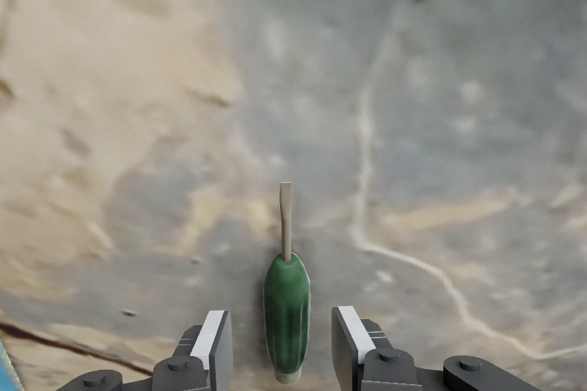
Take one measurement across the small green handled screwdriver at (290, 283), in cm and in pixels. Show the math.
Real size ≈ 1.5 cm
Edges: (263, 283), (310, 283)
Size in the image = 310 - 263 = 47 px
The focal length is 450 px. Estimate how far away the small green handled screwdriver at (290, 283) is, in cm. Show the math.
Depth = focal length × real size / size in the image = 450 × 1.5 / 47 = 14.4 cm
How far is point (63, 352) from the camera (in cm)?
18.6
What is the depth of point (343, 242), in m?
0.150
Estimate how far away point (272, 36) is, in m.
0.107
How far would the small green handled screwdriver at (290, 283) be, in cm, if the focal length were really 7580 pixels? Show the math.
Depth = focal length × real size / size in the image = 7580 × 1.5 / 47 = 241.9 cm
